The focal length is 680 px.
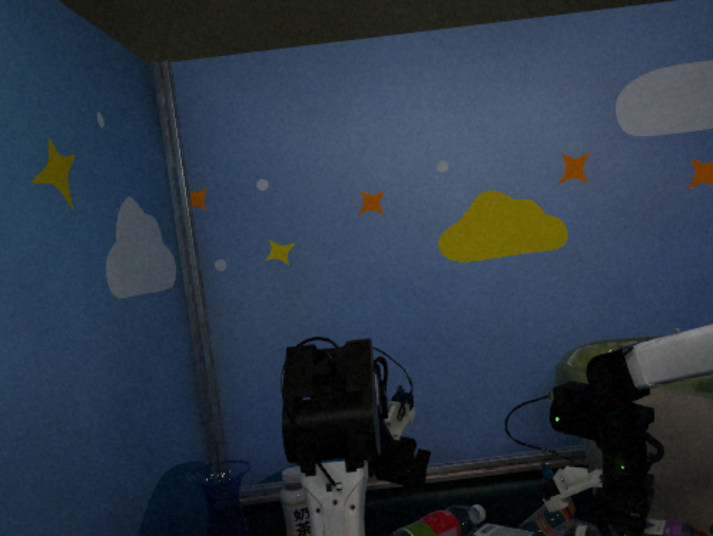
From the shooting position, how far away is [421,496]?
133.1cm

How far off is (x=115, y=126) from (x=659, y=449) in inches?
36.81

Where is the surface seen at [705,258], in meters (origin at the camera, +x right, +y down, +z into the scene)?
(0.692, -0.019, 1.322)

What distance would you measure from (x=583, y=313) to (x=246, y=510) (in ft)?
2.556

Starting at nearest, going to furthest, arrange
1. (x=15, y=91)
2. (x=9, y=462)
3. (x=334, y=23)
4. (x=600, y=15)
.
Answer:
(x=9, y=462), (x=15, y=91), (x=600, y=15), (x=334, y=23)

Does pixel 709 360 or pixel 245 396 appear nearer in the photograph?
pixel 709 360

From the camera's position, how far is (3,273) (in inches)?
29.45

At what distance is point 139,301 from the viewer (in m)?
1.114

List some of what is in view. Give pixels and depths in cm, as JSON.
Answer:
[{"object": "plastic bottle", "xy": [444, 523], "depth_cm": 112.0}]

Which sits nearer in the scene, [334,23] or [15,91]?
[15,91]

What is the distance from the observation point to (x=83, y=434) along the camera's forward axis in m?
0.867

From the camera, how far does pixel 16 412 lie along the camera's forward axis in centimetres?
73.2

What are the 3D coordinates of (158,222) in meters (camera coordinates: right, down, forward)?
(-0.360, -0.081, 1.256)

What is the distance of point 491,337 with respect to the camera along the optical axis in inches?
52.83

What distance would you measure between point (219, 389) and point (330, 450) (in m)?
0.749

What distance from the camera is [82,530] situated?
82.8 centimetres

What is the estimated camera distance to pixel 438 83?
1.325 meters

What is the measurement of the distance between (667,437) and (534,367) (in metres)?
0.356
